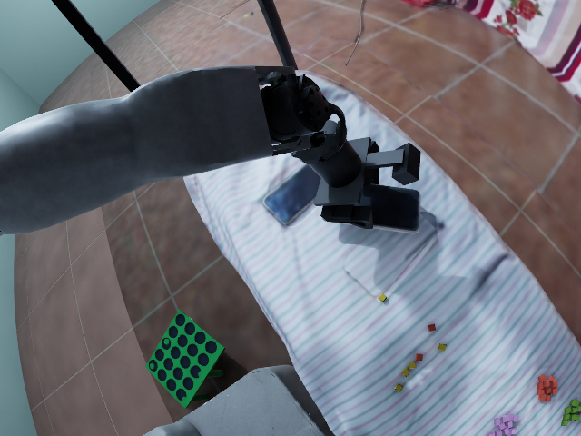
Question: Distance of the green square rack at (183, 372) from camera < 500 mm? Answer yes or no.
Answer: No.

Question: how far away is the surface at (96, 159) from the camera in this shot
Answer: 191 mm.

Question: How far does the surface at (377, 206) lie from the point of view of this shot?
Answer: 442 mm.

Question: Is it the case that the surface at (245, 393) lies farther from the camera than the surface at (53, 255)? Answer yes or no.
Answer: No.

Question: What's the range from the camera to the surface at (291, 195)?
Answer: 532 mm.

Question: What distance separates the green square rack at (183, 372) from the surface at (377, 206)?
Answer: 761 mm.

